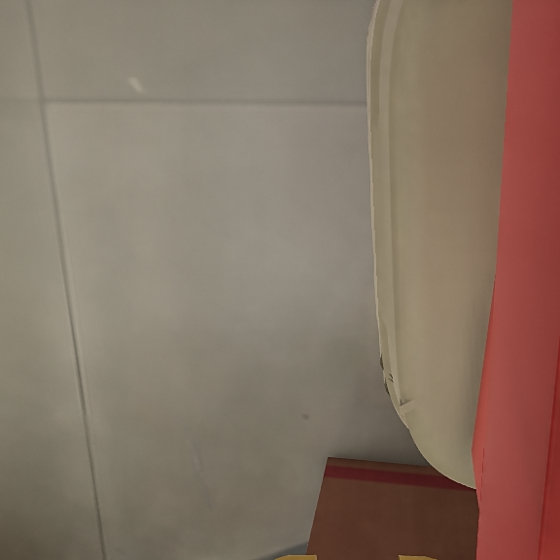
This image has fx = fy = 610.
### From the hand camera, give point (556, 0)'s vertical offset from the gripper centerline. Measure in centimetres. Just the number. Positive means up.
7.7

### Would moving the gripper 4 centimetres in its pointing direction leave it still before point (556, 0)?
No.

